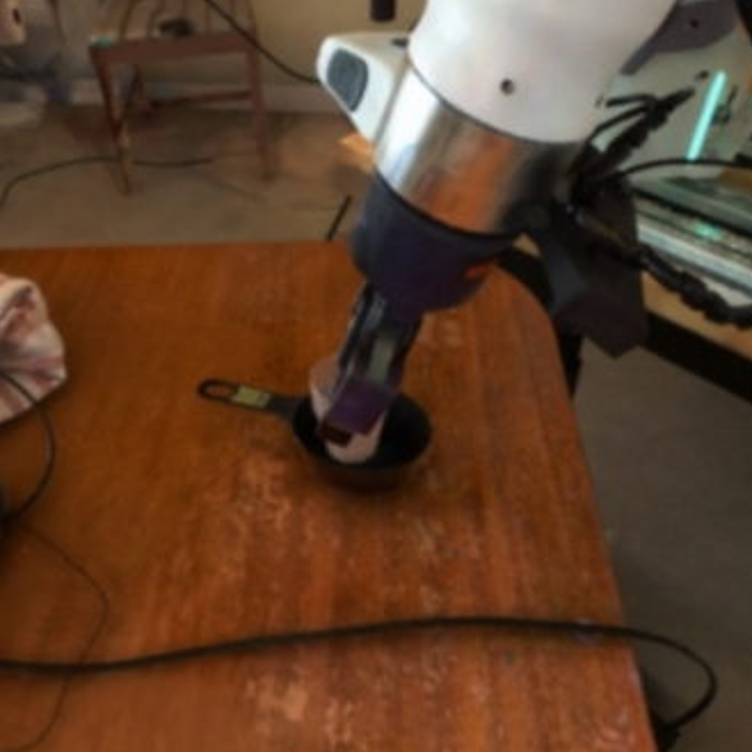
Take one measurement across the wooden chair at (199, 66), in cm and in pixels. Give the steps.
Real span ≈ 45.2 cm
Edge pixels: (98, 77), (257, 61)
Span in the image = √((257 − 98)² + (77 − 61)²) = 160 px
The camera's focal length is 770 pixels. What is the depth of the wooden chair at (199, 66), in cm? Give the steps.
Depth = focal length × real span ÷ span in the image = 770 × 45.2 ÷ 160 = 217.5 cm
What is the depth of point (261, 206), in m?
2.313
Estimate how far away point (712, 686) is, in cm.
46.5
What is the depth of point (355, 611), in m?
0.457
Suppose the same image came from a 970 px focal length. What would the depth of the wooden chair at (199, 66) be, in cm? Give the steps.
Depth = focal length × real span ÷ span in the image = 970 × 45.2 ÷ 160 = 274.0 cm
